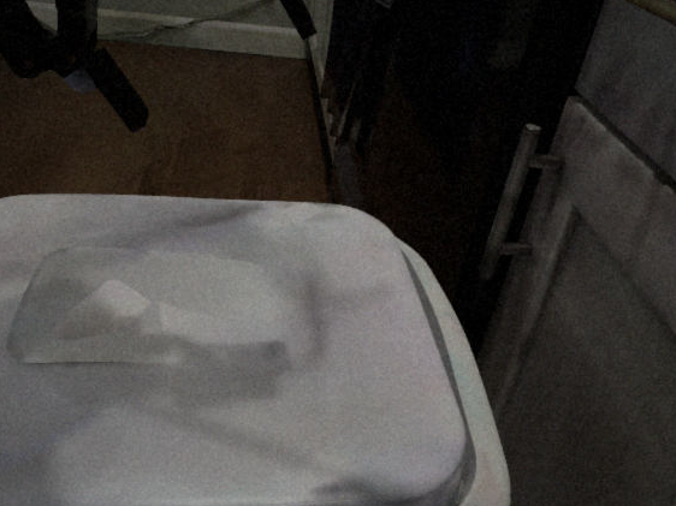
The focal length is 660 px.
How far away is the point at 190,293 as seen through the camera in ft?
1.297

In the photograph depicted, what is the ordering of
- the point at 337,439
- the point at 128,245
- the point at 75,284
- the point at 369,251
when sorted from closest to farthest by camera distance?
the point at 337,439 < the point at 75,284 < the point at 128,245 < the point at 369,251

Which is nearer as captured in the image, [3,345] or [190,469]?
[190,469]

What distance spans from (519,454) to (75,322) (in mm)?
356

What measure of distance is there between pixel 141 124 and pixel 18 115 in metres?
1.814

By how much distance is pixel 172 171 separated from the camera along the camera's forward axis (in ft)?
5.701

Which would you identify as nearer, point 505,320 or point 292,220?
point 292,220

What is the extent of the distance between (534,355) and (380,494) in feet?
0.830

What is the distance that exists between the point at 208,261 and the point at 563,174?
253mm

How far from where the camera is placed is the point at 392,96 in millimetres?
857

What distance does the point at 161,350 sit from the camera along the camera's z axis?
352 millimetres

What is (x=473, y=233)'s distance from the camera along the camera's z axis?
21.93 inches

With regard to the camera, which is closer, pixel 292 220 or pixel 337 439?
pixel 337 439

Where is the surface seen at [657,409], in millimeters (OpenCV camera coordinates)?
(173, 84, 374)

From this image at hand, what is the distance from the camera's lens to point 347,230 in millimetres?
481

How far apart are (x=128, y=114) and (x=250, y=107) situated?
1918 millimetres

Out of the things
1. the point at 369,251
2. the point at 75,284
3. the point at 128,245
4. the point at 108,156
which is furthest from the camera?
the point at 108,156

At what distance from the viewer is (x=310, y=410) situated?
337mm

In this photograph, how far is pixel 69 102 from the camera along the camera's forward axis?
2.001m

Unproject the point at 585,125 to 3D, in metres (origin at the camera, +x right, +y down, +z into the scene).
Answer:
(0.164, -0.085, 0.447)

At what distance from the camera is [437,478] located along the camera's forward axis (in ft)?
1.032

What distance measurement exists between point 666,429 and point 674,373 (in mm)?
31

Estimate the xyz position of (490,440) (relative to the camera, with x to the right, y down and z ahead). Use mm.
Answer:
(81, 100, 366)
